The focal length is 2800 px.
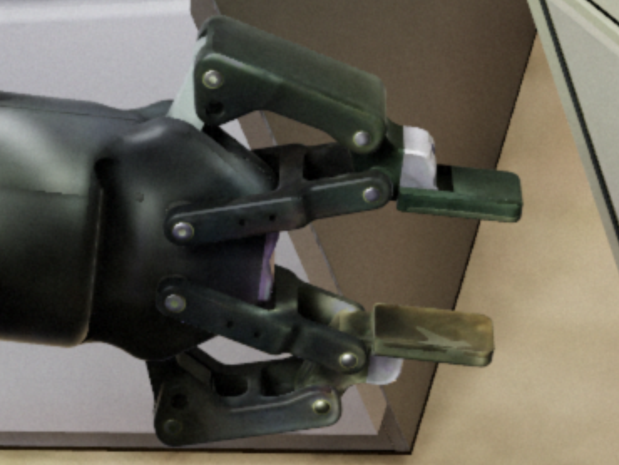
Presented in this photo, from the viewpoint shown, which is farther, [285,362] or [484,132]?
[484,132]

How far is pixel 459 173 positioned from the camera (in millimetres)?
848

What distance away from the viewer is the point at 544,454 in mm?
1350

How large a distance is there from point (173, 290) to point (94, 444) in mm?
608

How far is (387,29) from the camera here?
1355 millimetres

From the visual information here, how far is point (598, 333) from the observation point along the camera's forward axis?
4.573ft

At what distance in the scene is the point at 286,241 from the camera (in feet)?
4.089

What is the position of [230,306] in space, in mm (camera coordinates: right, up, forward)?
(-24, -22, 847)

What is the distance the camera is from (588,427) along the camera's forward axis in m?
1.353

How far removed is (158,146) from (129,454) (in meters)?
0.626

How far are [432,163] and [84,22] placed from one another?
14.65 inches

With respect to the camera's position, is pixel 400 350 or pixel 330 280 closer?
pixel 400 350

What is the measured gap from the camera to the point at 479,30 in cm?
147.8

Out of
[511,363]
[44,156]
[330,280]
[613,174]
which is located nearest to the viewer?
[44,156]

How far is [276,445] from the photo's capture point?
1.400 meters

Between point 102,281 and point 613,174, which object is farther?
point 613,174

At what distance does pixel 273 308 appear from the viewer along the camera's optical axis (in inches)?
33.78

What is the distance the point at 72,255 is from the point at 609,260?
650 millimetres

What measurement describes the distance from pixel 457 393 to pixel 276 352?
21.59 inches

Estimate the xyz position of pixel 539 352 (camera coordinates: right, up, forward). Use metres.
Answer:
(0.115, -0.060, 1.397)

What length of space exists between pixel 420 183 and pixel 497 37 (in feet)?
2.230

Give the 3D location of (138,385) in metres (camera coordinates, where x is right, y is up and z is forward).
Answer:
(-0.083, -0.074, 1.357)

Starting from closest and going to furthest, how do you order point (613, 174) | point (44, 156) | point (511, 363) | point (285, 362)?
point (44, 156)
point (285, 362)
point (613, 174)
point (511, 363)
